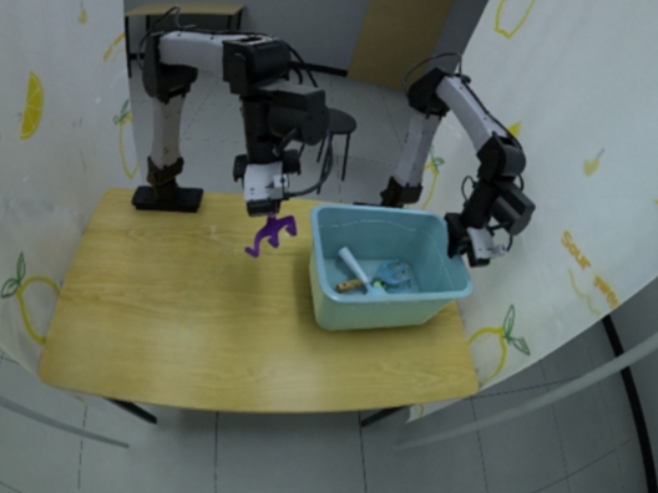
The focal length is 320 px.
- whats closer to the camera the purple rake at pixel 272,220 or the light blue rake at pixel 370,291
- The purple rake sits closer.
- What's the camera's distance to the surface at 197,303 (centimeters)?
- Somewhere near 66 cm.
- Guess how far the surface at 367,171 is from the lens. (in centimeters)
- Depth: 236 cm.
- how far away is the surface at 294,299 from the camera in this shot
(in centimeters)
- Maybe 72 cm.
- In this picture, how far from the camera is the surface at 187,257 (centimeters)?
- It's about 72 cm away.
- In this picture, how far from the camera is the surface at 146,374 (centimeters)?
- 53 cm or so.
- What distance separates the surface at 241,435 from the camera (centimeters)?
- Roughly 110 cm from the viewpoint.
